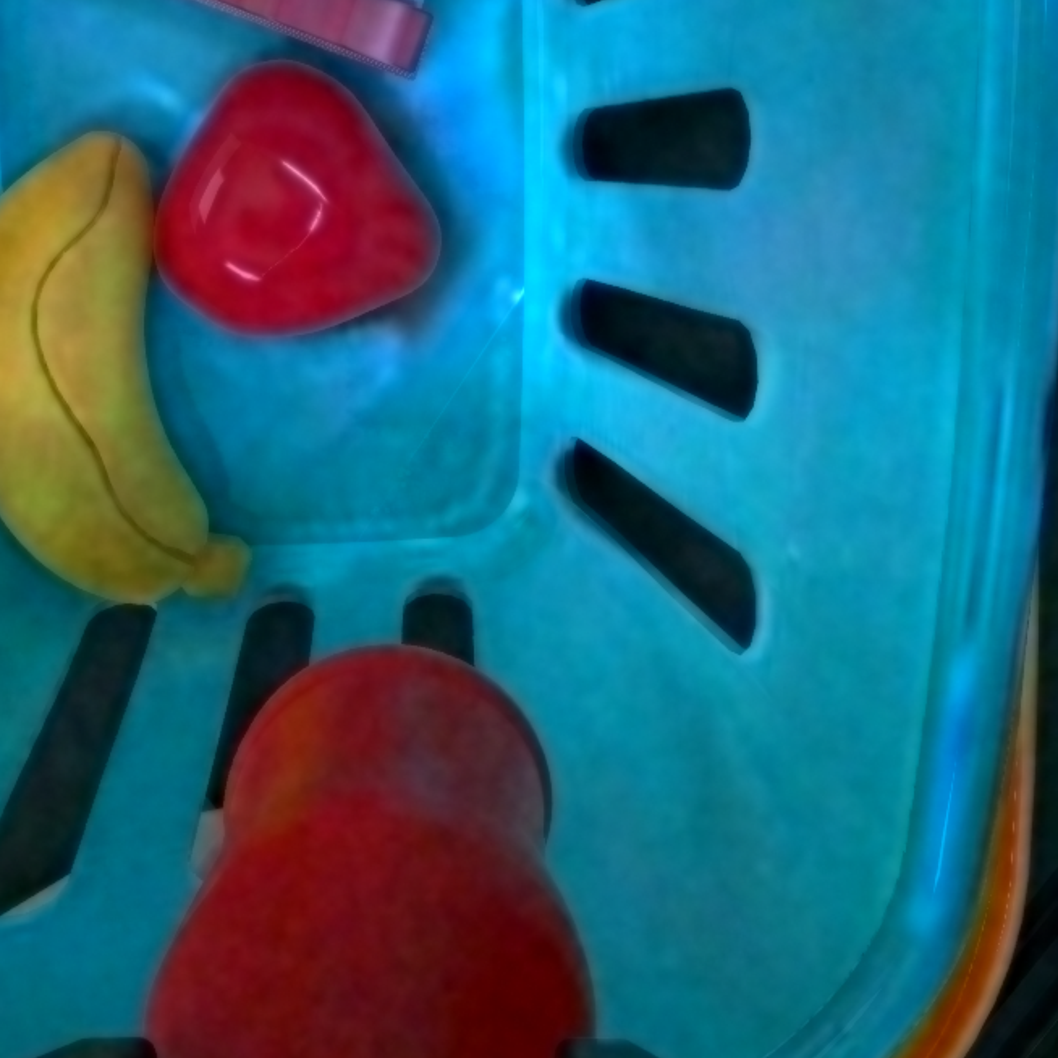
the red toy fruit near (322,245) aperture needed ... 1.9 in
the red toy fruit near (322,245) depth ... 8.7 in
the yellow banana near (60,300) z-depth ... 8.3 in
